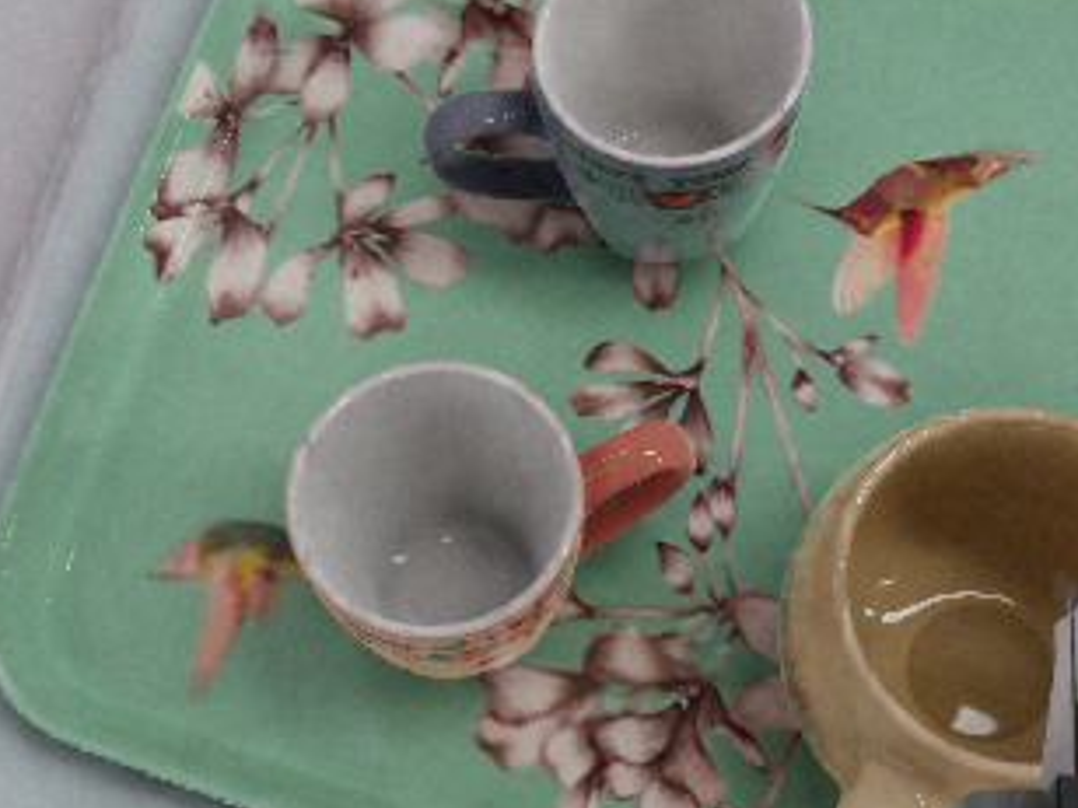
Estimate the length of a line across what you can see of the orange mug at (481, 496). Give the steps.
Actual span ~ 6.9 cm
Opposite edges: (360, 381), (570, 581)
Span in the image = sqrt((570 - 360)**2 + (581 - 381)**2) = 290 px
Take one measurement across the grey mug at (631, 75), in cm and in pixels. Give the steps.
Actual span ~ 7.0 cm
Opposite edges: (532, 36), (790, 140)
Span in the image = sqrt((790 - 532)**2 + (140 - 36)**2) = 278 px
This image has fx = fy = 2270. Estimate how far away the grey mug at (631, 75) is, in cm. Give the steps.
Distance = focal length * actual span / span in the image = 2270 * 7.0 / 278 = 57.2 cm
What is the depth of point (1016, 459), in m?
0.563
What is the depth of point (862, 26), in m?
0.657
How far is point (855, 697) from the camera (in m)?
0.508
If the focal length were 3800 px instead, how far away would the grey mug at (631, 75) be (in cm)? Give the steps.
Distance = focal length * actual span / span in the image = 3800 * 7.0 / 278 = 95.7 cm
